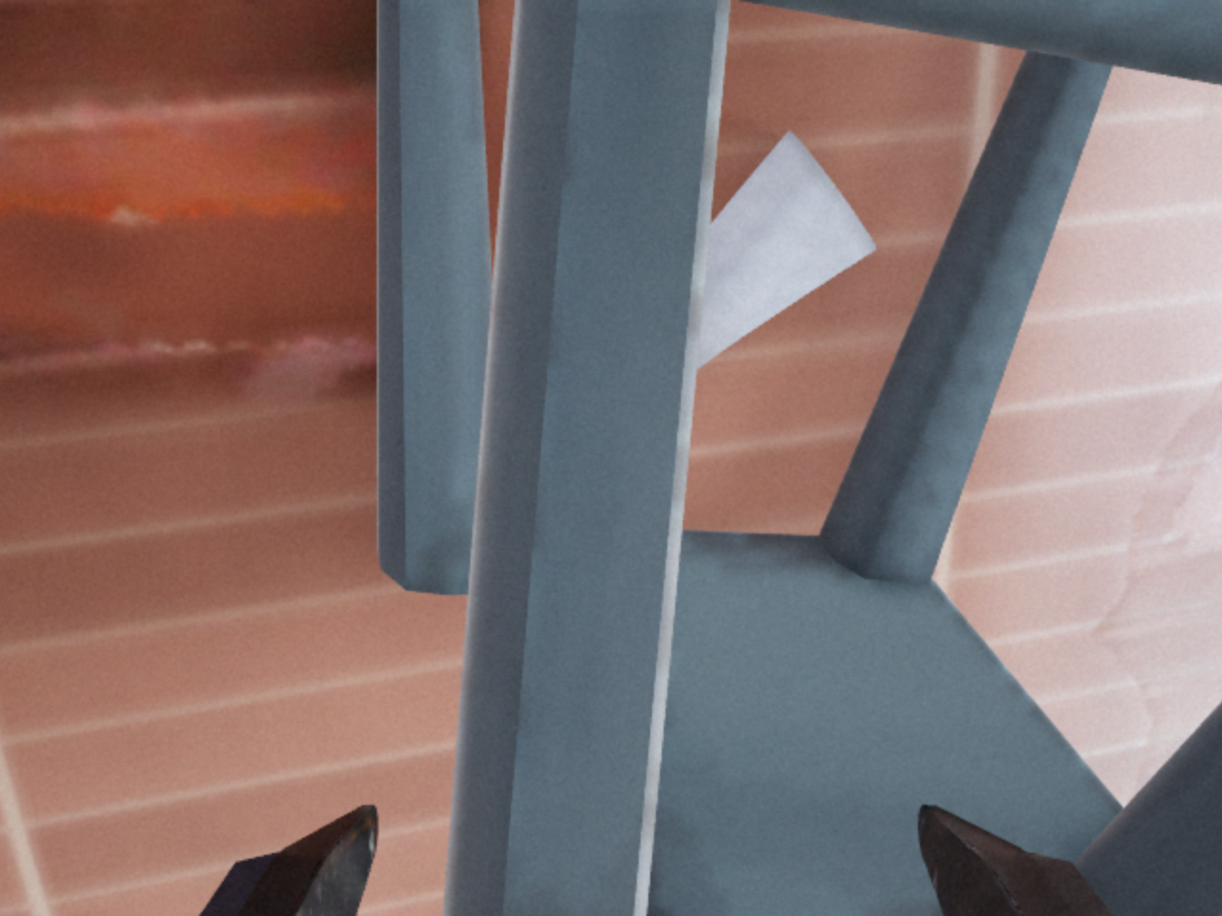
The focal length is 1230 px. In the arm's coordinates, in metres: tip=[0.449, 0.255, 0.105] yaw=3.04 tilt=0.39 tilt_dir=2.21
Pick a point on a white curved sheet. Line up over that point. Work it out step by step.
White curved sheet: pixel (813, 232)
Where the gripper would land: (610, 723)
Gap right in the picture ~ 0.131 m
Gap up in the picture ~ 0.033 m
Picture right, in the arm's axes = (cos(yaw), sin(yaw)) = (cos(3.04), sin(3.04)) = (-0.995, 0.101)
Picture up, in the arm's axes = (-sin(yaw), cos(yaw)) = (-0.101, -0.995)
Move = gap right * picture right + gap up * picture up = 0.131 * (-0.995, 0.101) + 0.033 * (-0.101, -0.995) = (-0.134, -0.020) m
Goal = tip + move = (0.449, 0.255) + (-0.134, -0.020) = (0.315, 0.235) m
Length of the move = sqrt((-0.134)**2 + (-0.020)**2) = 0.135 m
Lined up already (within 0.02 m)? 0.135 >= 0.02, so no
